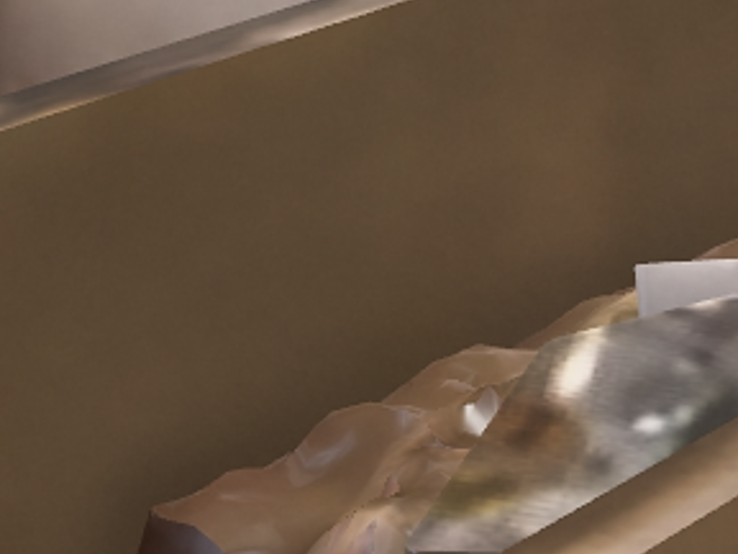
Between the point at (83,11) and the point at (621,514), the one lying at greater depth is the point at (83,11).
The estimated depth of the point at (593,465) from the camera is 29.6 cm.
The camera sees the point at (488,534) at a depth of 28.4 cm.
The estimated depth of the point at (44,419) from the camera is 30.0 cm.
